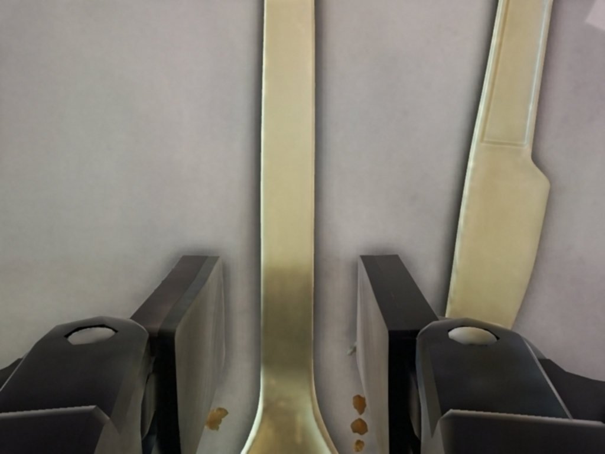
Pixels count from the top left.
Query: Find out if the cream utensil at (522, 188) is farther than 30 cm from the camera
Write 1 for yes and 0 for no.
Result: 0
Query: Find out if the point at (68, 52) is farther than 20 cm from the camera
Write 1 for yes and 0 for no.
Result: 0
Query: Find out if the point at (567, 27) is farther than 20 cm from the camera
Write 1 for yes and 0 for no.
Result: 0
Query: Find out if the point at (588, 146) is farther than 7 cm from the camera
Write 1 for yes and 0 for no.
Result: 1
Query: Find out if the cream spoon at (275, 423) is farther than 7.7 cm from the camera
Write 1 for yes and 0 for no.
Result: 1
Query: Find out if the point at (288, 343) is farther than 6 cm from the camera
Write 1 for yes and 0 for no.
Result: 1
